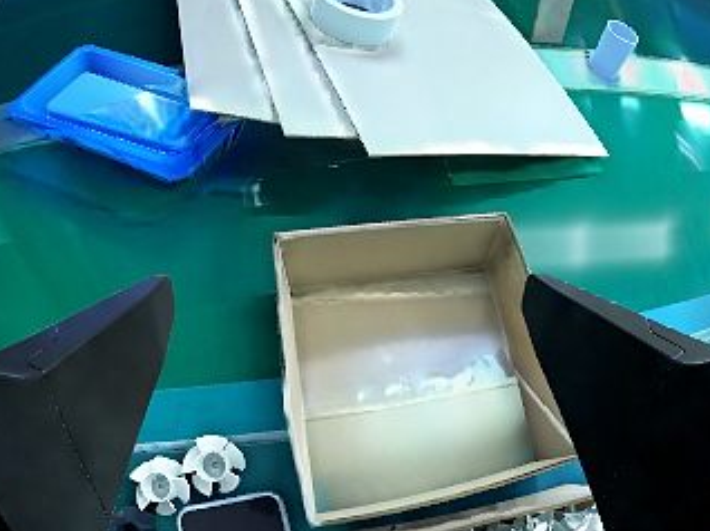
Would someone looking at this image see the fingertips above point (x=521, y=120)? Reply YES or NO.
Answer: NO.
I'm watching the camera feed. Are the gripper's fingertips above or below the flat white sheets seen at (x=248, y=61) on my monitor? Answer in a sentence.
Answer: The gripper's fingertips appear below the flat white sheets seen at (x=248, y=61) in the 2D image.
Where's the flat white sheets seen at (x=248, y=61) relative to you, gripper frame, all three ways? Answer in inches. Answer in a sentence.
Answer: Go 2.9 inches to the left, 1.8 inches up and 14.7 inches forward.
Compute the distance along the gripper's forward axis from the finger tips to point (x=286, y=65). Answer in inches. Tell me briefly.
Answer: 14.3 inches more.
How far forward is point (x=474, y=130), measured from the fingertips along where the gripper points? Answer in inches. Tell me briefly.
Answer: About 13.0 inches along the axis.
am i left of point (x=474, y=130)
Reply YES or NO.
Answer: YES
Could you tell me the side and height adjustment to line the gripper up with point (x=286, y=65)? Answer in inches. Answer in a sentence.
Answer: Shift 1.4 inches to the left and 1.6 inches up.
